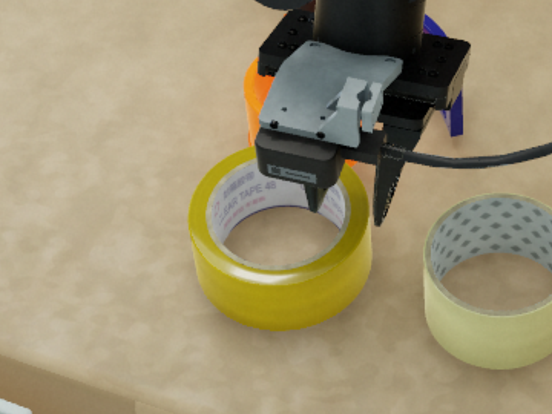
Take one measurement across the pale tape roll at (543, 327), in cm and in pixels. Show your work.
Actual span: about 9.8 cm
Edge pixels: (500, 193), (500, 369)
Apparent span = 369 - 193 = 176 px
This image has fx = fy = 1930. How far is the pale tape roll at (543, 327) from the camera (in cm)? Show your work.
Depth = focal length * actual span / apparent span = 1930 * 9.8 / 176 = 107.5 cm
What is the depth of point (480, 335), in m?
1.051
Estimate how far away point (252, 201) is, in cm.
113.9
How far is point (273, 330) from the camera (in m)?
1.097
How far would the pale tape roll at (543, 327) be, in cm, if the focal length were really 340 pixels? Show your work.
Depth = focal length * actual span / apparent span = 340 * 9.8 / 176 = 18.9 cm
